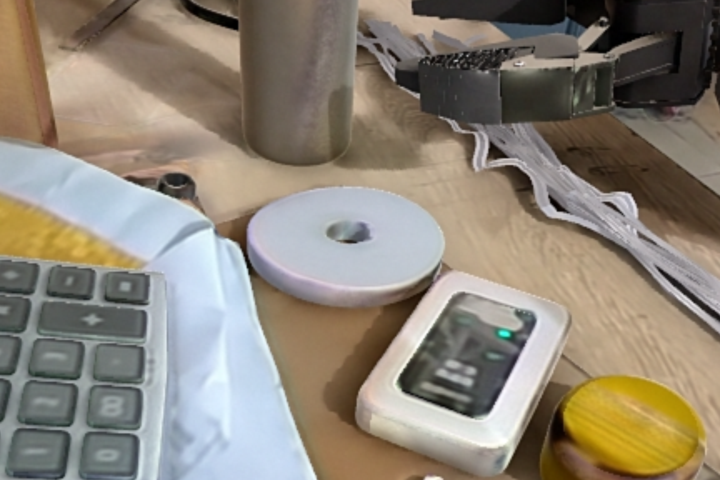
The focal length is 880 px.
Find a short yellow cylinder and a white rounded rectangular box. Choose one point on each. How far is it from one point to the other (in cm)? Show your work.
Short yellow cylinder: pixel (625, 472), depth ≈ 29.1 cm
White rounded rectangular box: pixel (474, 342), depth ≈ 34.9 cm
Offset in the image plane ≈ 6.4 cm
Depth offset = 34.9 - 29.1 = 5.8 cm
Distance = √(offset in the image plane² + depth offset²) = √(6.4² + 5.8²) = 8.6 cm
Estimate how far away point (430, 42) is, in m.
0.620
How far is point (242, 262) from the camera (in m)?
0.391
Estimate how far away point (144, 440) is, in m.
0.290
